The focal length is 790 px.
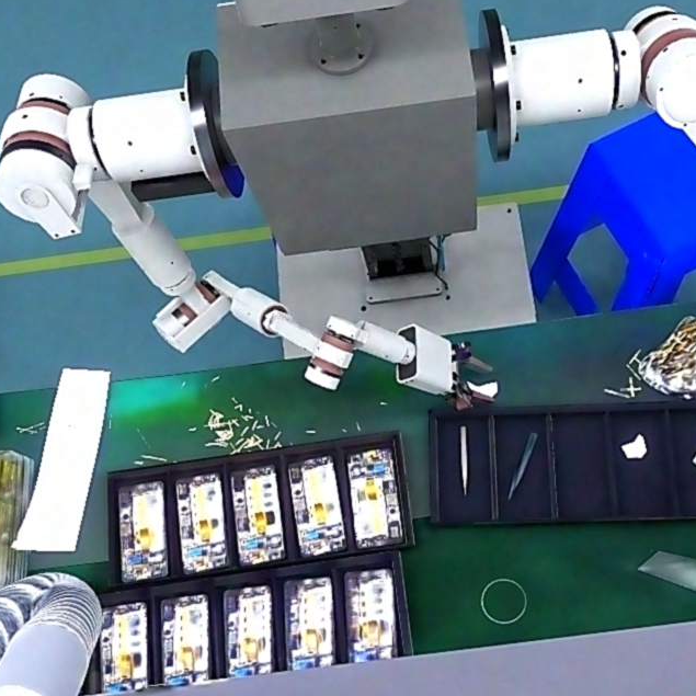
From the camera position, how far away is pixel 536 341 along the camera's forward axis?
132.9cm

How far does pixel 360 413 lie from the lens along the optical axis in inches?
52.42

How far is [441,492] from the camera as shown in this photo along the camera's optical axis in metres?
1.250

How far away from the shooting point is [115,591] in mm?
1262

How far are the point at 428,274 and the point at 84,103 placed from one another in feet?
2.885

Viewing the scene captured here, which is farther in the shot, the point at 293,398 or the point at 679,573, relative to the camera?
the point at 293,398

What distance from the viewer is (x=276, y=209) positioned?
39.41 inches

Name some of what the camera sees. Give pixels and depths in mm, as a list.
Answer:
- phone board (253, 660): 1171 mm
- black tray (597, 479): 1216 mm
- white sheet (72, 452): 1387 mm

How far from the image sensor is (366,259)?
164.4cm

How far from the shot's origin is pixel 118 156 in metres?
0.955

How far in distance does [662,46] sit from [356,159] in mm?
362

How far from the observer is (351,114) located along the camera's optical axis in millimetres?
845

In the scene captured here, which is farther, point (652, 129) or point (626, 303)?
point (626, 303)

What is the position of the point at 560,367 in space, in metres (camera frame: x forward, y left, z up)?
(1.305, -0.360, -0.033)

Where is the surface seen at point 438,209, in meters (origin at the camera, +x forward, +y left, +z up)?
(1.023, -0.118, 0.177)

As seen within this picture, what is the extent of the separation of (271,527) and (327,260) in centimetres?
73.5

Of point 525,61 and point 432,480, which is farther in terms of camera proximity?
point 432,480

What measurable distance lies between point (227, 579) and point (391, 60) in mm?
785
